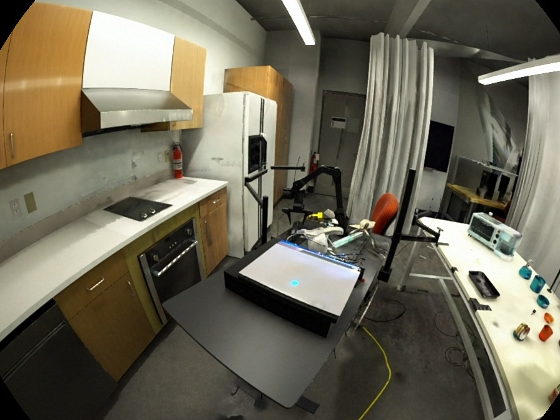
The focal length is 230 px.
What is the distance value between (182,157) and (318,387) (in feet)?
7.653

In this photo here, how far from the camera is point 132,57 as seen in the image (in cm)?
96.2

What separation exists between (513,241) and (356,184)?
7.128 feet

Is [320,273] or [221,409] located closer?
[320,273]

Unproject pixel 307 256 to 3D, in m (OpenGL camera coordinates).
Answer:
(0.113, -0.192, -0.909)

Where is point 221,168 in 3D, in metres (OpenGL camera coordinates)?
(-0.554, 0.399, -2.081)

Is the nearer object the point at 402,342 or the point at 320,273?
the point at 320,273

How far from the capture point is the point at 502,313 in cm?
63.2

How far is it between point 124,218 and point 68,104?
2.530ft

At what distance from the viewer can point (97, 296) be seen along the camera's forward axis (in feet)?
2.631

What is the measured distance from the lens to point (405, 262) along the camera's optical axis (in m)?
2.449

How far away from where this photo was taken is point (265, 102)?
85.10 inches

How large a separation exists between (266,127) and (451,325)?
272.5cm

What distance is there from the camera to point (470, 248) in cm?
123.6

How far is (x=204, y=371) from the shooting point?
3.791 ft

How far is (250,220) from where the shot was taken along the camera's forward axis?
2.277 meters

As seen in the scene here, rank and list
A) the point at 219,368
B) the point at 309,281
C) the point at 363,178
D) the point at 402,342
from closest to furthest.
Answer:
the point at 309,281, the point at 219,368, the point at 402,342, the point at 363,178
